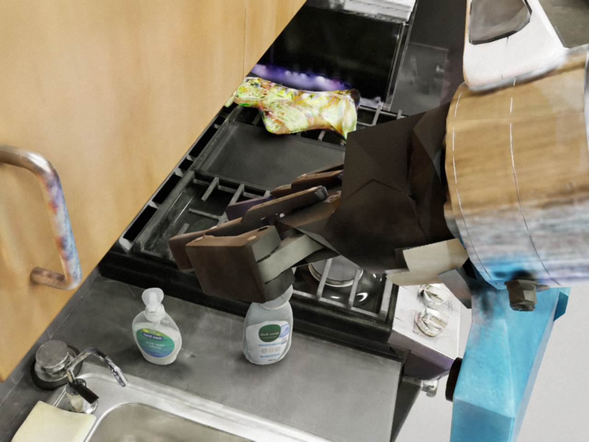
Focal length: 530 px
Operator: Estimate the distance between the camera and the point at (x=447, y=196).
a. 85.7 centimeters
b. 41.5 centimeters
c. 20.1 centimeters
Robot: c
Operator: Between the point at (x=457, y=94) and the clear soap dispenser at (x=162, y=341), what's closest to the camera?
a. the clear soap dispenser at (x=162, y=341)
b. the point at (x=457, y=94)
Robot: b
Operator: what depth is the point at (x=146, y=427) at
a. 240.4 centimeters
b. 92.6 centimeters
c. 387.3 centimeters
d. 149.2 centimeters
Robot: b
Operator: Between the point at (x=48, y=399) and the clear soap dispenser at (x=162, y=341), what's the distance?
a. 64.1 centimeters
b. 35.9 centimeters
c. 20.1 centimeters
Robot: c
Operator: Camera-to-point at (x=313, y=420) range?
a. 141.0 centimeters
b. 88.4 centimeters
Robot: b
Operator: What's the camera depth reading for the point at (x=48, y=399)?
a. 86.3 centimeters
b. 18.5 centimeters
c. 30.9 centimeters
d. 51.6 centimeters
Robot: a
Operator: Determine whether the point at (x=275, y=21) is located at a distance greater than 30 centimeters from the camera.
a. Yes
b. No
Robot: a
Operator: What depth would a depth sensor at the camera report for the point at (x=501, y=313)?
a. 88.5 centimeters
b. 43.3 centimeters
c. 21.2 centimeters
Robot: c
